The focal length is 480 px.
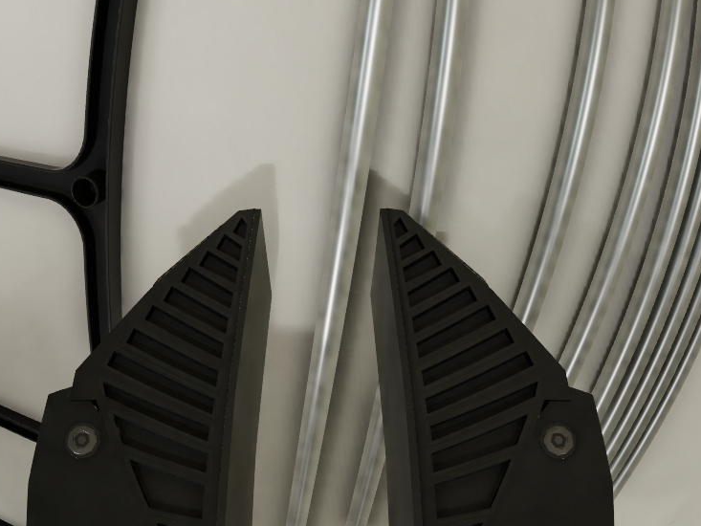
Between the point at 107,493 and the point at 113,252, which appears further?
the point at 113,252

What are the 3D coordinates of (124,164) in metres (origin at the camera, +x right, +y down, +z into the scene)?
(-0.074, -0.031, 0.143)

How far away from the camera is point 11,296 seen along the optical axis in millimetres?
166

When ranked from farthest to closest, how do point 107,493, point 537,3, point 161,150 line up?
point 161,150 > point 537,3 > point 107,493

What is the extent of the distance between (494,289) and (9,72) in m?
0.19

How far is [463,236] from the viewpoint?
0.15m

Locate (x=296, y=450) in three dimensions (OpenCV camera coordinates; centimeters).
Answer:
(-2.1, 7.8, 18.7)

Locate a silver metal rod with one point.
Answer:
[371, 10]

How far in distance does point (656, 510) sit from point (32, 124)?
1.137 feet

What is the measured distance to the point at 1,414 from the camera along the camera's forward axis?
18.7 cm

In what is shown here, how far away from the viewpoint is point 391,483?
0.08 meters

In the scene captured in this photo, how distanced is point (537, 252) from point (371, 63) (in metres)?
0.08

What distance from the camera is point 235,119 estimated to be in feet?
0.45

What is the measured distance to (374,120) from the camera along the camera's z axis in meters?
0.13

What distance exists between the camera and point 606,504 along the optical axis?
0.180 feet

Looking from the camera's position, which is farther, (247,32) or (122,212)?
(122,212)

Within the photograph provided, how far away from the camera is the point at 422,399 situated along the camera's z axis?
0.07 m
